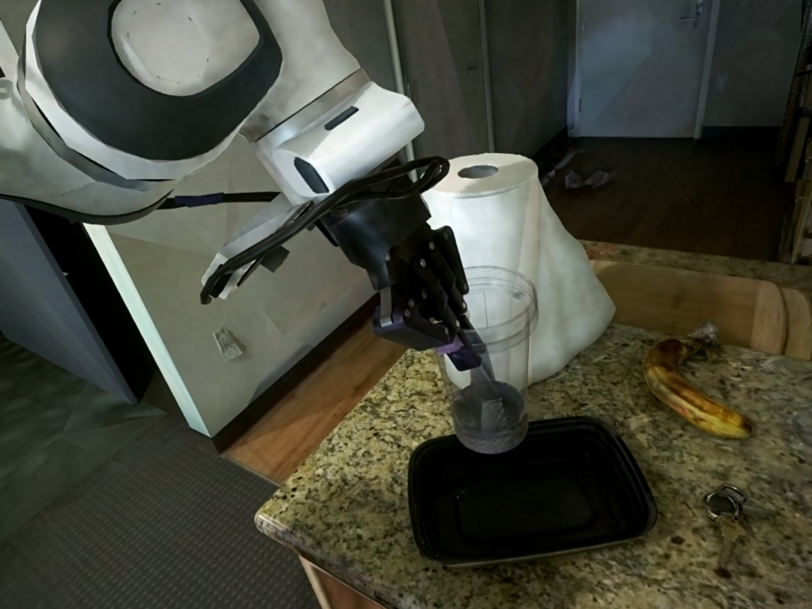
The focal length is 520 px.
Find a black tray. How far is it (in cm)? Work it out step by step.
Pixel: (540, 511)
Opposite edges: (409, 511), (643, 473)
Apparent size = √((643 - 409)² + (511 - 473)²) = 237 px
True size ≈ 23.0 cm
Depth = focal length · true size / apparent size = 520 · 23.0 / 237 = 50.5 cm
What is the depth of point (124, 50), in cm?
21.7
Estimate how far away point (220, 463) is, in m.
1.99
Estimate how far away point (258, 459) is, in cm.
197.4
